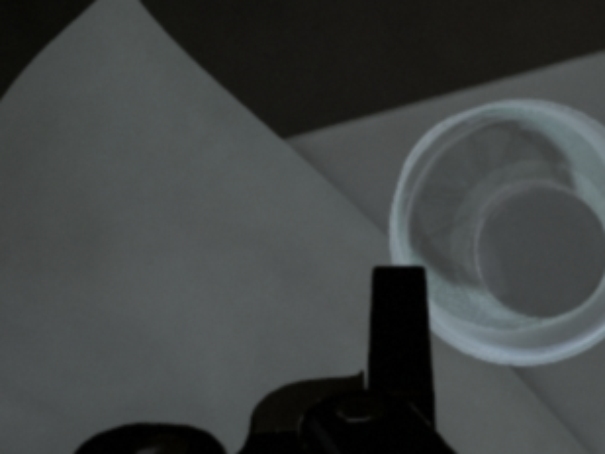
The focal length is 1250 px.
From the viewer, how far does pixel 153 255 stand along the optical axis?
42.4cm

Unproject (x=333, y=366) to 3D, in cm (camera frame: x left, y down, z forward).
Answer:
(-1.1, 4.8, 42.7)

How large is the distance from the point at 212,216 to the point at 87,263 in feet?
0.156

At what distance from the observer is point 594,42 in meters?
1.160

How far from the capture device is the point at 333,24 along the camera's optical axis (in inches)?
46.49

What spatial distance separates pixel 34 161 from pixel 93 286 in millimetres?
46

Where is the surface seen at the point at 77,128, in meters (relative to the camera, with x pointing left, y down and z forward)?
(0.074, -0.033, 0.426)

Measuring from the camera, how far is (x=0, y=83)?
121.3 cm

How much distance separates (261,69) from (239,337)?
0.797 metres

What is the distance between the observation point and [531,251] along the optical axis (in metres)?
0.250

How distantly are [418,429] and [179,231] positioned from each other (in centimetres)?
32.2

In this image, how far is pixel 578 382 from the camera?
1.466 feet

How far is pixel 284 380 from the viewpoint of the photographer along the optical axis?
41.1cm

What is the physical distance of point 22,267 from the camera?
0.412 meters

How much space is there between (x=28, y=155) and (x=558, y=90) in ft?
0.599

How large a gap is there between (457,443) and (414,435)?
330 millimetres

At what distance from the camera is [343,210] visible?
1.468 ft

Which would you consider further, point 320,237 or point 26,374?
point 320,237

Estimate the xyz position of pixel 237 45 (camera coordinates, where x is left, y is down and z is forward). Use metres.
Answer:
(0.060, -0.170, 1.191)
